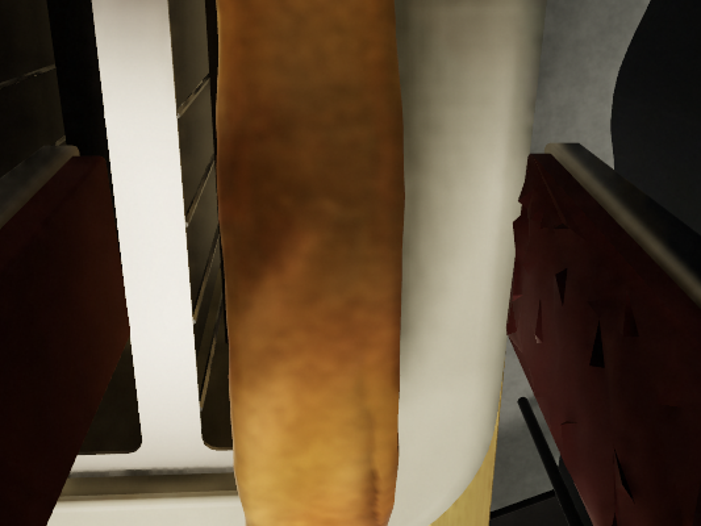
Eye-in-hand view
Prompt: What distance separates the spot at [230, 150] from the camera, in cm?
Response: 6.0 centimeters, roughly.

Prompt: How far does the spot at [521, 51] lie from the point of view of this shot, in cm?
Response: Maybe 10.7 centimeters.

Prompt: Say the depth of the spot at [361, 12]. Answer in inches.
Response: Close to 2.4 inches.

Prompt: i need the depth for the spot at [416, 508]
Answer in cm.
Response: About 13.6 centimeters.

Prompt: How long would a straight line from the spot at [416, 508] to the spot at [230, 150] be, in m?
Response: About 0.098 meters apart.

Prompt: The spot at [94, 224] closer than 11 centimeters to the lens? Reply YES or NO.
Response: YES

